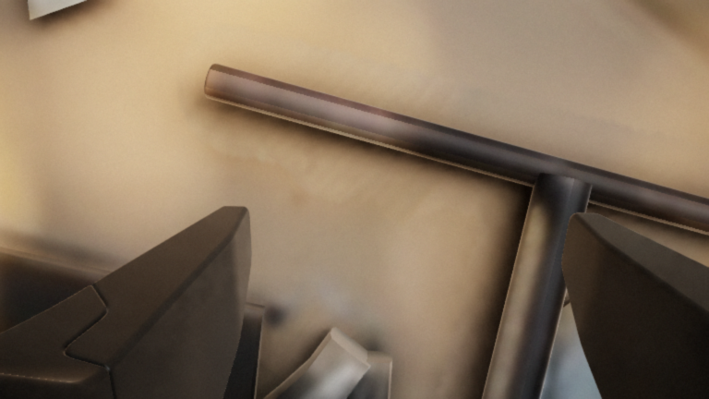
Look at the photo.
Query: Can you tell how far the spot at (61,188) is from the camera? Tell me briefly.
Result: The range from the camera to the spot at (61,188) is 20.4 cm.
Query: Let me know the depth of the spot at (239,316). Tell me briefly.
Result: The spot at (239,316) appears at a camera distance of 10.2 cm.
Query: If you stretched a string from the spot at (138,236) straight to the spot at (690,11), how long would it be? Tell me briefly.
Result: Measured point to point, the spot at (138,236) and the spot at (690,11) are 17.2 cm apart.
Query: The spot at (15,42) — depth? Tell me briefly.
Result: Looking through the camera, the spot at (15,42) is about 20.6 cm away.
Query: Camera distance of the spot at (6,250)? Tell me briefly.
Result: From the viewpoint of this photo, the spot at (6,250) is 19.5 cm away.
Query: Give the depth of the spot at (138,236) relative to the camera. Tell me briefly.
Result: From where the picture was taken, the spot at (138,236) is about 20.1 cm away.
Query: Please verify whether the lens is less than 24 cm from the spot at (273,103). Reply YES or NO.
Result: YES
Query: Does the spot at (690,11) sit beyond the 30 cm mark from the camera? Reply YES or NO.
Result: NO
